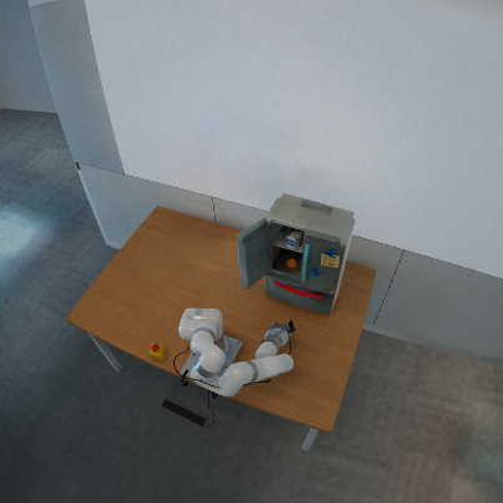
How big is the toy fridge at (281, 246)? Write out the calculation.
Real span ≈ 51.3 cm
Edge pixels: (237, 235), (345, 264)
Apparent span = √((345 − 237)² + (264 − 235)²) = 112 px
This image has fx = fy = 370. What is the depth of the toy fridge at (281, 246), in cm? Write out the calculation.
Depth = focal length × real span / apparent span = 370 × 51.3 / 112 = 169.5 cm
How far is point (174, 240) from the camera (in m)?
2.371
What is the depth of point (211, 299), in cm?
205.3
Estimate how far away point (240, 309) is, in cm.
200.5
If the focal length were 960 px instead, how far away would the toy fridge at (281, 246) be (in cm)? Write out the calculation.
Depth = focal length × real span / apparent span = 960 × 51.3 / 112 = 439.7 cm
